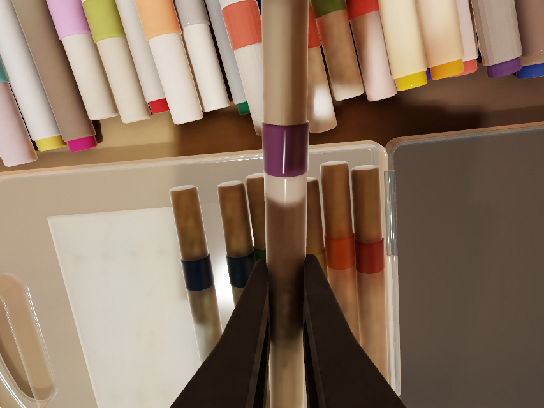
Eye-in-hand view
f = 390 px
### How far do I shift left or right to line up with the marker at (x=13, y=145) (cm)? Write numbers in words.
Left nine centimetres.

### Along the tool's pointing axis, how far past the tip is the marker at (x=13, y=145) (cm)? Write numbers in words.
Four centimetres.

